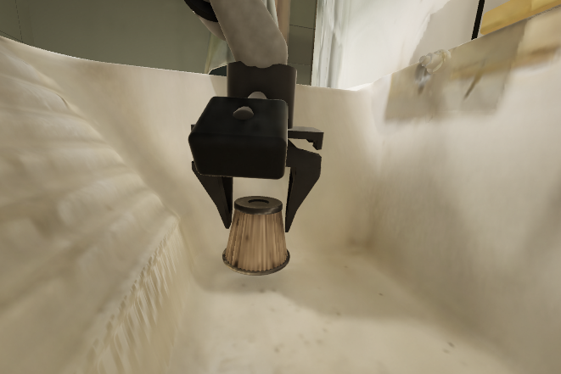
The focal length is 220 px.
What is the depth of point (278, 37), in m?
0.148
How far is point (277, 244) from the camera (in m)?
0.208
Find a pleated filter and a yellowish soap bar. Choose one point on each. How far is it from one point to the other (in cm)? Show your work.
Pleated filter: pixel (262, 214), depth ≈ 19.7 cm
Yellowish soap bar: pixel (501, 14), depth ≈ 16.1 cm
Gap across the image ≈ 23.5 cm
Depth gap = 19.7 - 16.1 = 3.6 cm
Total distance = sqrt(gap across the image^2 + depth gap^2) = sqrt(23.5^2 + 3.6^2) = 23.8 cm
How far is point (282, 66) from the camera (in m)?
0.156
